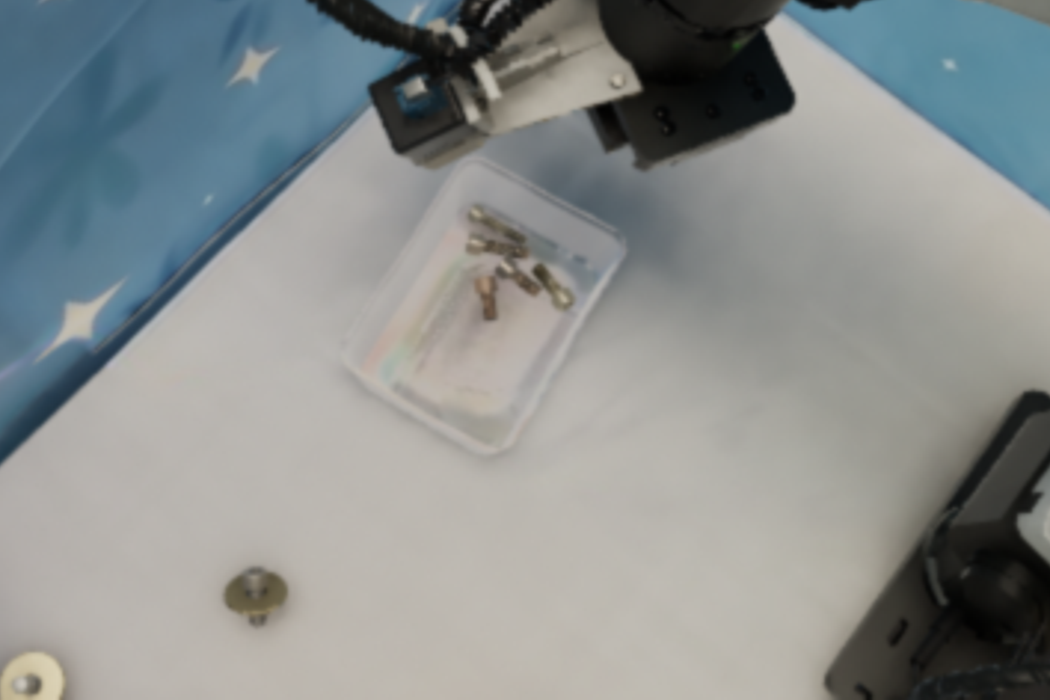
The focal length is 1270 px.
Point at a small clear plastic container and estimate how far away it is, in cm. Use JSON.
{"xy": [487, 404], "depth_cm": 69.0}
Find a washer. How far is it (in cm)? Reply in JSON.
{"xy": [238, 600], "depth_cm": 63.8}
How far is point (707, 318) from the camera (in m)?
0.712
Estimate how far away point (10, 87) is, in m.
0.443
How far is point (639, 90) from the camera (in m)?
0.457
